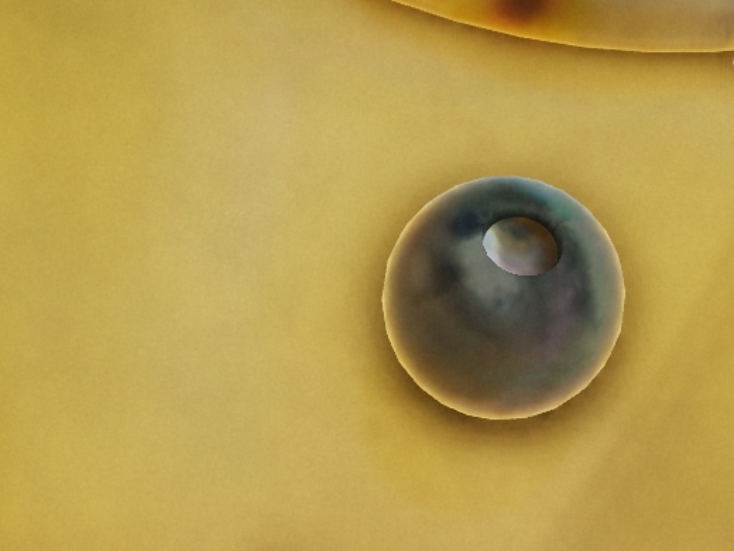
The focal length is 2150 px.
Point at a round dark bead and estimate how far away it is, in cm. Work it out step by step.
Location: (537, 305)
Edge pixels: (503, 176), (503, 419)
Apparent size = 419 - 176 = 243 px
Physical size ≈ 1.8 cm
Distance = focal length · physical size / apparent size = 2150 · 1.8 / 243 = 15.9 cm
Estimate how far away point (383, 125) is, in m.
0.178
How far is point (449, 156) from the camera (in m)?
0.177
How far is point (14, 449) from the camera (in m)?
0.162
